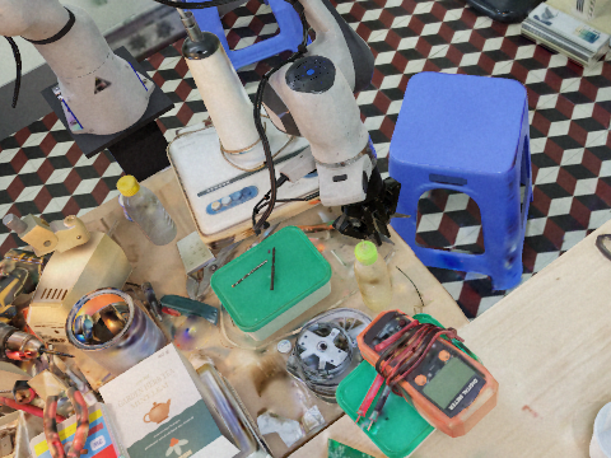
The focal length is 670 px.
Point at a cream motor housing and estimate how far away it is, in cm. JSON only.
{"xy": [97, 266], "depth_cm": 106.1}
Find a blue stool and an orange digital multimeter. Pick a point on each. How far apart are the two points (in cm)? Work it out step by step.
Blue stool: pixel (465, 130), depth ≈ 147.2 cm
Orange digital multimeter: pixel (466, 382), depth ≈ 80.8 cm
Gap across the image ≈ 40.4 cm
Depth gap = 147.2 - 80.8 = 66.4 cm
Distance = √(gap across the image² + depth gap²) = √(40.4² + 66.4²) = 77.7 cm
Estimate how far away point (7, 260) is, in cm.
113.6
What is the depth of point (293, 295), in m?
1.044
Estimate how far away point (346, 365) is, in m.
1.010
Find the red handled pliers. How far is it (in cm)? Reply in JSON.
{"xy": [54, 444], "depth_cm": 81.7}
